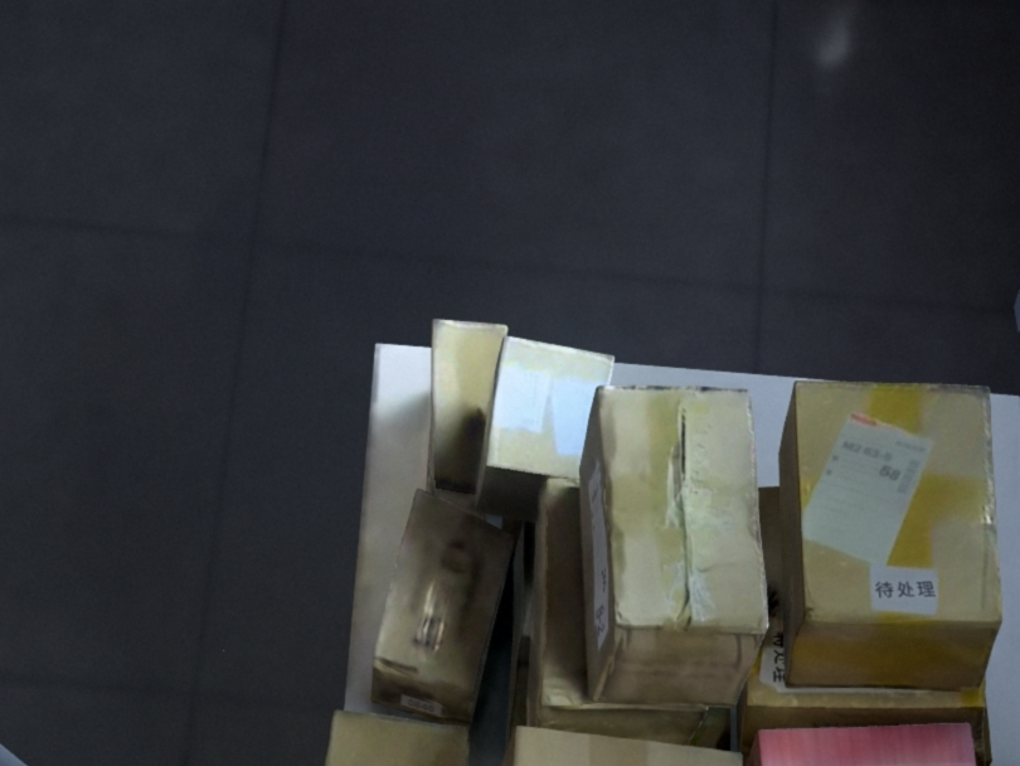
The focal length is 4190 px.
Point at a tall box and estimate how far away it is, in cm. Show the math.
Pixel: (656, 633)
Opposite edges: (666, 385), (680, 705)
Apparent span = √((680 − 666)² + (705 − 385)²) = 320 px
Physical span ≈ 27.3 cm
Depth = focal length × physical span / apparent span = 4190 × 27.3 / 320 = 357.5 cm
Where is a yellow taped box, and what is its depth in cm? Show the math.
Pixel: (907, 525)
Opposite edges: (886, 383), (894, 689)
Apparent span = √((894 − 886)² + (689 − 383)²) = 306 px
Physical span ≈ 25.6 cm
Depth = focal length × physical span / apparent span = 4190 × 25.6 / 306 = 350.5 cm
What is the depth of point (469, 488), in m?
3.77
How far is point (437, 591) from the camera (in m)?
3.71
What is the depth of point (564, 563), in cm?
360.3
